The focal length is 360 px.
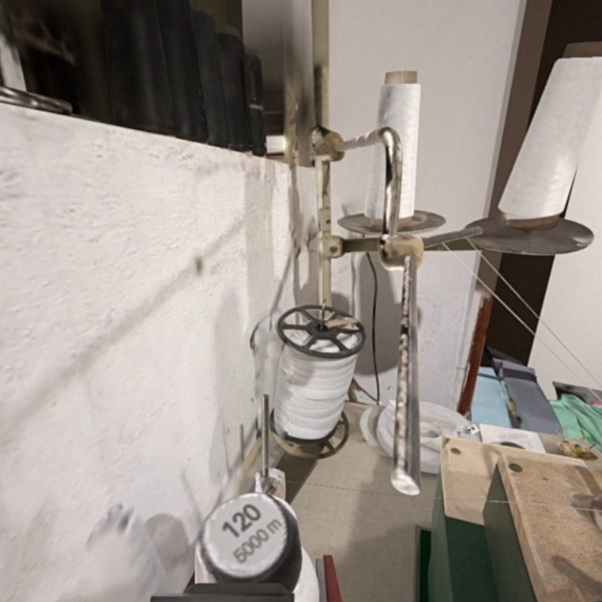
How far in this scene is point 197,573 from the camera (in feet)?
0.372

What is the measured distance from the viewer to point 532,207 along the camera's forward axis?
0.427 metres

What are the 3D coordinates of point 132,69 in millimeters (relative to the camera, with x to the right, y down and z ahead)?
(-120, -163, 272)

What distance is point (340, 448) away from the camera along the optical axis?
499 millimetres

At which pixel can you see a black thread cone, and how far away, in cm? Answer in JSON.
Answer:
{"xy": [134, 95], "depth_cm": 27.6}

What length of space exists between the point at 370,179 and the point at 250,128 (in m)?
0.166

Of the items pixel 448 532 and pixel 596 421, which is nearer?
pixel 448 532

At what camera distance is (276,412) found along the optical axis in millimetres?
498

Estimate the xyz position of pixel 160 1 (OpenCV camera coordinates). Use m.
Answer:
(-0.109, -0.232, 0.303)

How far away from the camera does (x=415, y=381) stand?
11.4cm

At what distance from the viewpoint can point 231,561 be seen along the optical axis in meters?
0.111

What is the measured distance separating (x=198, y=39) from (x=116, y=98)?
12.1cm

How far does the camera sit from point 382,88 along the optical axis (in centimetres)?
44.7

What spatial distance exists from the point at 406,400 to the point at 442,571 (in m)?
0.290

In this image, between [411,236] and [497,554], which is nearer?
[411,236]

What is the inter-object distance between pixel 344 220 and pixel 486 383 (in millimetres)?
646

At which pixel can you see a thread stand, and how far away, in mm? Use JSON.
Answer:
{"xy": [555, 241], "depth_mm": 449}

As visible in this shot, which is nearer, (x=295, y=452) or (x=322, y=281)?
(x=295, y=452)

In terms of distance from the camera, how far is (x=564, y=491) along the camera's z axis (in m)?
0.233

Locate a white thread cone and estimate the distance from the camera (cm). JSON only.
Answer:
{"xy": [579, 80], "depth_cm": 37.4}

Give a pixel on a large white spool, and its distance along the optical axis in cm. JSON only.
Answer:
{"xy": [326, 364], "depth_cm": 42.4}
